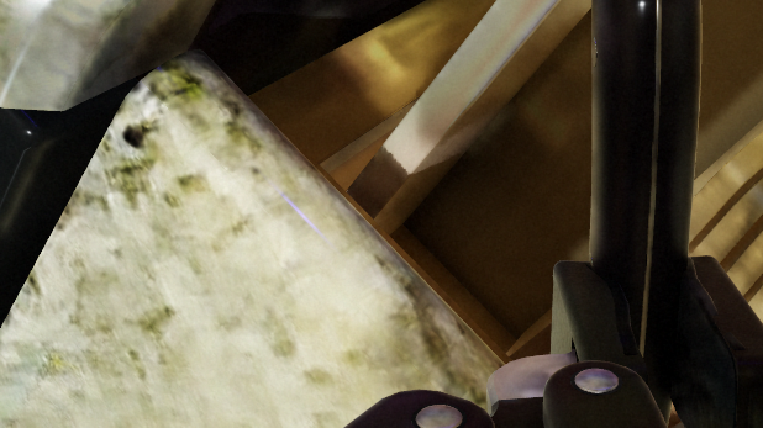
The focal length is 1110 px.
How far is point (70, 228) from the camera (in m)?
0.316
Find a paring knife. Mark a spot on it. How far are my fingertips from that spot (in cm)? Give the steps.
Where the fingertips would meet: at (631, 315), depth ≈ 17.0 cm
Paring knife: at (659, 57), depth ≈ 14.3 cm
Forward = object depth - fingertip depth = 14.3 - 17.0 = -2.7 cm
Right of the fingertips ≈ 0.0 cm
Down from the fingertips ≈ -3.7 cm
Distance = √(forward² + right² + down²) = √((-2.7)² + 0.0² + (-3.7)²) = 4.6 cm
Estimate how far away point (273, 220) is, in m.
0.278
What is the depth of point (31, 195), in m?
0.315
